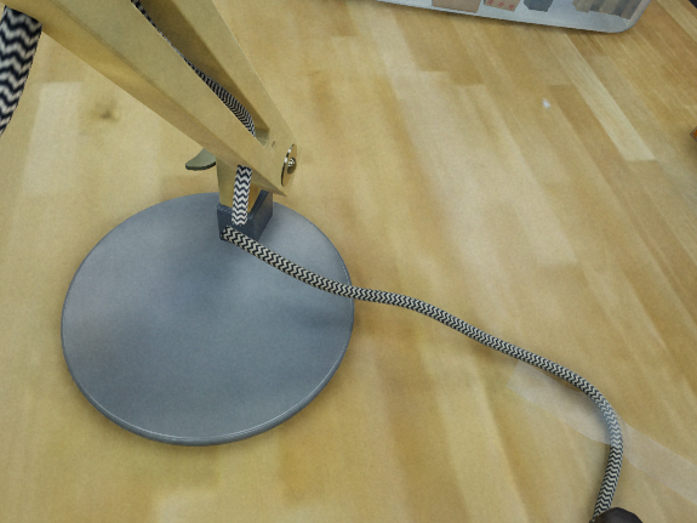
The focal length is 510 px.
Which one is more distant from the lens: pixel x=175, y=149 or pixel x=342, y=339?
Answer:
pixel x=175, y=149
checking depth order, pixel x=161, y=22 or pixel x=633, y=482 nearer the camera?
Answer:
pixel x=161, y=22
Estimate the distance that separates pixel x=175, y=149 and pixel x=342, y=339. Use centimetres.
Answer:
17.3 centimeters
